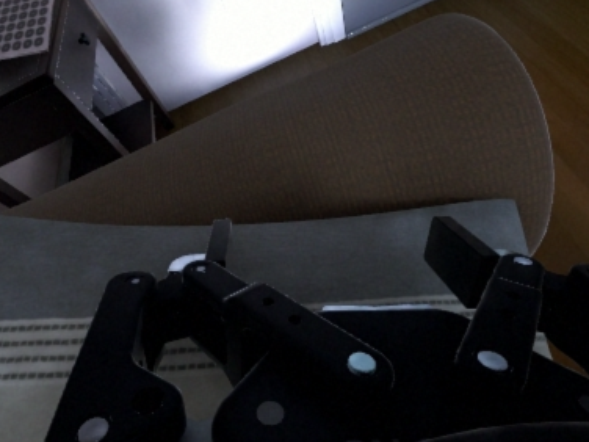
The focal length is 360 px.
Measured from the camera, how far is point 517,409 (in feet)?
0.231

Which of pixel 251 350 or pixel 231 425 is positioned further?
pixel 251 350

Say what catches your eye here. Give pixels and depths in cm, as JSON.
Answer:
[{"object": "dotted square sheet", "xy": [30, 16], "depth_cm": 83.1}]

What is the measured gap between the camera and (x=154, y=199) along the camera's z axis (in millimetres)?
260

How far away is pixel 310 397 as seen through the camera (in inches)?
2.72

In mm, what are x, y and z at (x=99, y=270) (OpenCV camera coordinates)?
(-94, 24, 158)

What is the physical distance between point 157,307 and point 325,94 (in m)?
0.211

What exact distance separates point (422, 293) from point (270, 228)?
83 millimetres

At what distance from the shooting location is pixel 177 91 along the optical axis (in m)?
1.484

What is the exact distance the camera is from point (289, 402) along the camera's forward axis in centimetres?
6.8

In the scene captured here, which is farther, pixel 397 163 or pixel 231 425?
pixel 397 163

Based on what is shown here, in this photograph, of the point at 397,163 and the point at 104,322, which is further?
the point at 397,163

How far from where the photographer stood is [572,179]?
98.0cm

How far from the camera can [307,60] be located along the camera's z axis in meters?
1.486

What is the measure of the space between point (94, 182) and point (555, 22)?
148.4cm

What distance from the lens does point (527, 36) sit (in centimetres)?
126.3

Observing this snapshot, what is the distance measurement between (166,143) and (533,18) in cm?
143.6

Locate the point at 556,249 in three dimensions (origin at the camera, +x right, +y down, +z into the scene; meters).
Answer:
(0.586, 0.072, 0.898)
